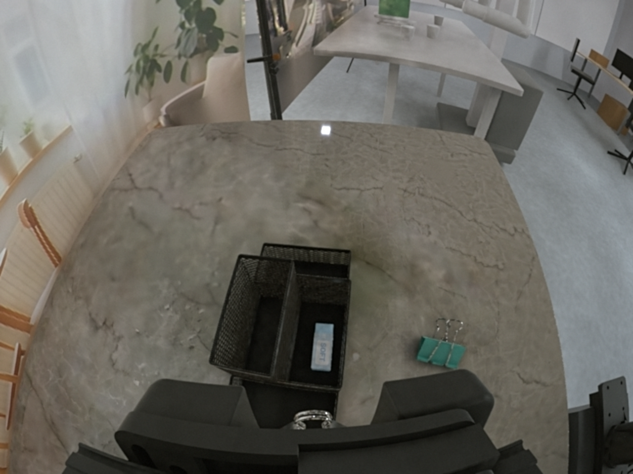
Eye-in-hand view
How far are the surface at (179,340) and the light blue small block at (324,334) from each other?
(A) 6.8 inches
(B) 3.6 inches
(A) 6.8 inches

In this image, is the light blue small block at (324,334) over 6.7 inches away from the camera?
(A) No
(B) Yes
(B) Yes

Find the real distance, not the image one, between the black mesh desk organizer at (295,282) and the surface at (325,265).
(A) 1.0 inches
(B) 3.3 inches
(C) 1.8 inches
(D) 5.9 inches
(B) 3.3 inches

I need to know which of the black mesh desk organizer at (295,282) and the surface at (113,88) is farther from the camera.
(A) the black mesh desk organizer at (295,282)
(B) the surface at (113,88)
(B) the surface at (113,88)

